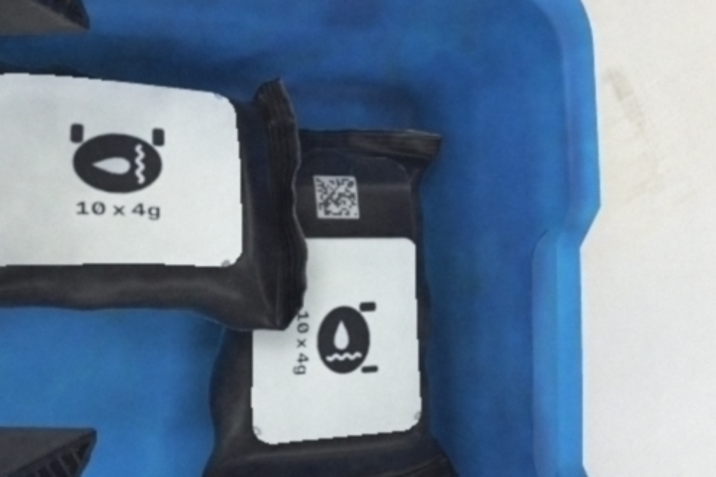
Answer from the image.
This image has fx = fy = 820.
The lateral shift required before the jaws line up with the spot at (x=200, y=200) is 0.020 m right.
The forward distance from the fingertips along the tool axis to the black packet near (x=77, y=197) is 0.021 m.
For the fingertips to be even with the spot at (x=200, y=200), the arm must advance 0.034 m.
